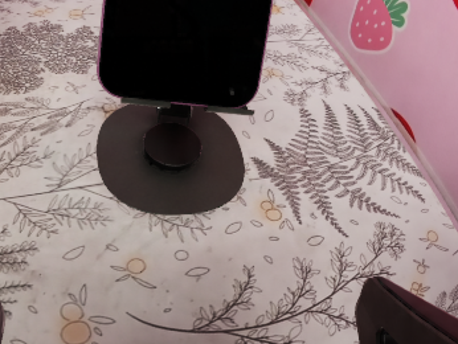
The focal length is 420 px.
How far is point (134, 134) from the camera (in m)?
0.240
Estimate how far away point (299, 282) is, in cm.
18.6
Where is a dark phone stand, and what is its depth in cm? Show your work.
Pixel: (162, 159)
Edge pixels: (96, 152), (244, 163)
Apparent span = sqrt((244 - 96)^2 + (163 - 152)^2) = 148 px
Real span: about 8.4 cm
Depth = focal length * real span / apparent span = 420 * 8.4 / 148 = 23.8 cm
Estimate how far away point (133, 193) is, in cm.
21.1
